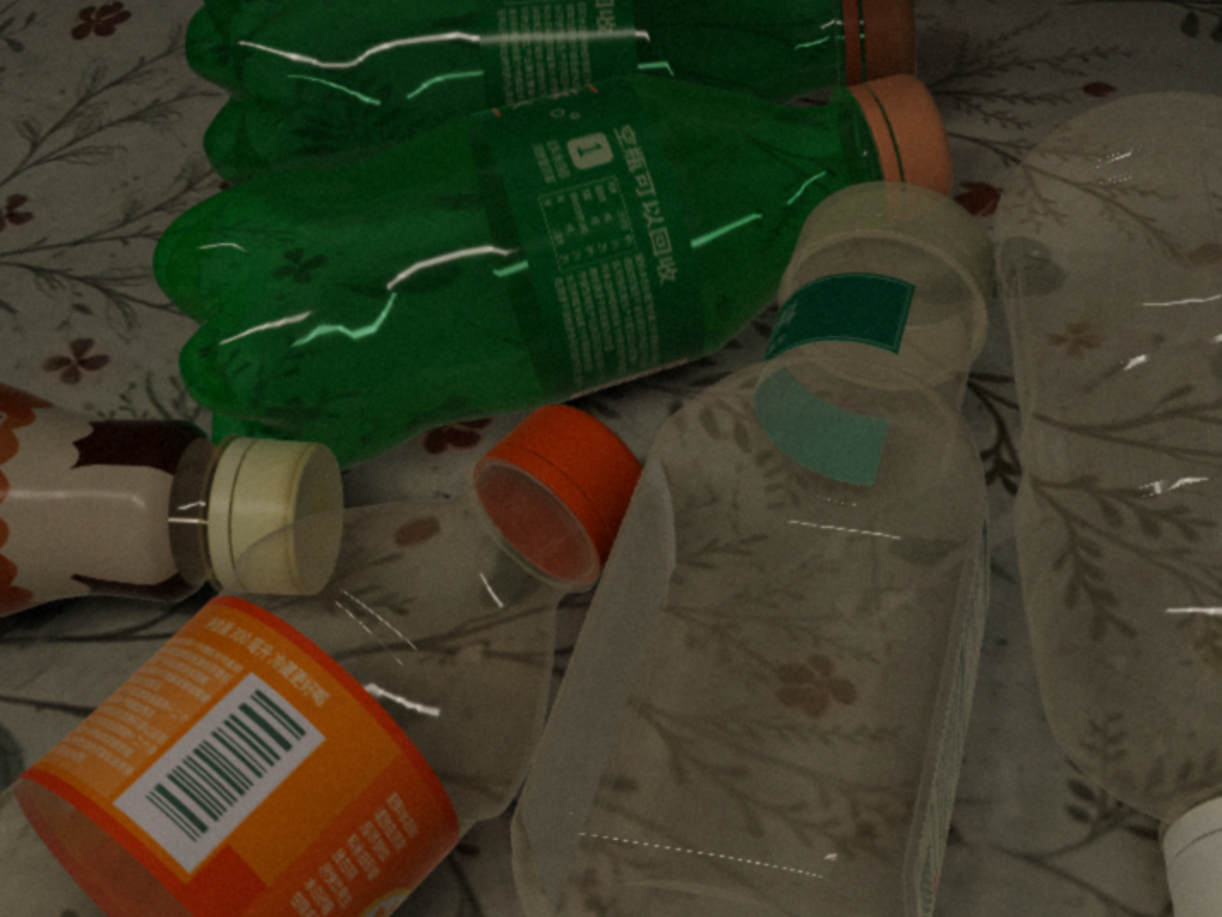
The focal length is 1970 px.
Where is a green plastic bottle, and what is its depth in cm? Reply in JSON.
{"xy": [619, 252], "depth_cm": 37.8}
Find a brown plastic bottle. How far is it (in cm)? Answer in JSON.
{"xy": [21, 501], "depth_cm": 36.2}
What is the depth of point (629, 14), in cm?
41.8
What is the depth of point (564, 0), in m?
0.42
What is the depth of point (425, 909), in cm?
34.3
